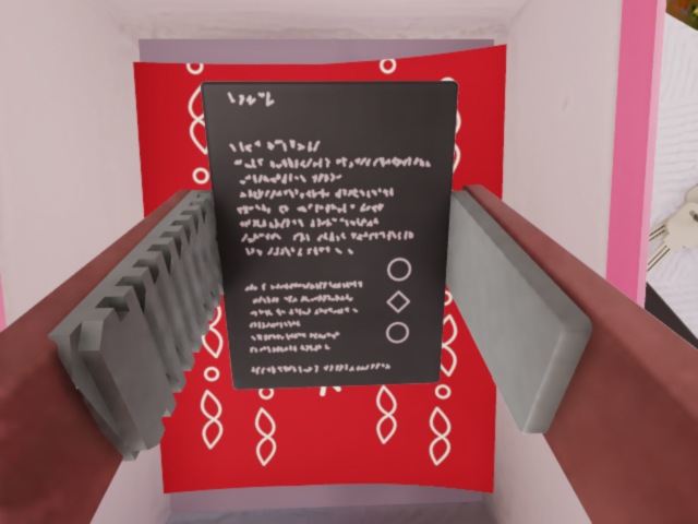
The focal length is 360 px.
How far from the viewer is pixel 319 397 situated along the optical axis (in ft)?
0.679

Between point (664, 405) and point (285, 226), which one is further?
point (285, 226)

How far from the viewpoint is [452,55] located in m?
0.185

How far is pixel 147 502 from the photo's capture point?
190mm

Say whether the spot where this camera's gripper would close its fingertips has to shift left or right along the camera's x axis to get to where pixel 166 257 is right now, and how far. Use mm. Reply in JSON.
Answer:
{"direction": "left", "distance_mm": 22}

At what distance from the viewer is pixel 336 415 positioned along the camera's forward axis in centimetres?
20.8

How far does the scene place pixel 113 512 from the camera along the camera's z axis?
16.2 centimetres

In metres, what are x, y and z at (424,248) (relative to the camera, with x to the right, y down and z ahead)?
(0.015, -0.003, 0.072)

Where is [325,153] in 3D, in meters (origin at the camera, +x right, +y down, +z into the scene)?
(-0.004, -0.020, 0.066)

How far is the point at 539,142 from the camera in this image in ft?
0.498

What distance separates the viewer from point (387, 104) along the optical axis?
0.064 meters

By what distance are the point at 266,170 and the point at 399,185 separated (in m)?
0.025

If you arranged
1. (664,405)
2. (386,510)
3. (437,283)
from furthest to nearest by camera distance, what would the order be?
(386,510) → (437,283) → (664,405)

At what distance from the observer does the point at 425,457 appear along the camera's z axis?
209 millimetres

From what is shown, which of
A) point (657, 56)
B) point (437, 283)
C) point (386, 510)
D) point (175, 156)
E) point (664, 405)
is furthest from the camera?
point (386, 510)

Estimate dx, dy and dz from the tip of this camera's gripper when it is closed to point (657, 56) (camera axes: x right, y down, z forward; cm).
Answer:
(8.6, -4.9, 2.2)

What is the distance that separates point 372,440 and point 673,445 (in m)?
0.204

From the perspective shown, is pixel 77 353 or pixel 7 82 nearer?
pixel 77 353

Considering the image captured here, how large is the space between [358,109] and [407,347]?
4.9 centimetres

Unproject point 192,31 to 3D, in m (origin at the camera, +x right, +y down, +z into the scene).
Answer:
(-0.079, -0.117, 0.182)

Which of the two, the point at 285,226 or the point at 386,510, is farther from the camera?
the point at 386,510

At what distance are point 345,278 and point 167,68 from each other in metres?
0.179

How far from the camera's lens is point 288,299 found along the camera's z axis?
2.89 inches

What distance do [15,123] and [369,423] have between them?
0.205 metres

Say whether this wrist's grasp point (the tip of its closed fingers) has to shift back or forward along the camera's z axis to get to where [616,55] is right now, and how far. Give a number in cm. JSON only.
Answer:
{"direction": "forward", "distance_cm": 3.5}

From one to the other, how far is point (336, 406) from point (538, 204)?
0.492 feet

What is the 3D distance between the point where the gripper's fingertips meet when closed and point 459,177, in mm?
137
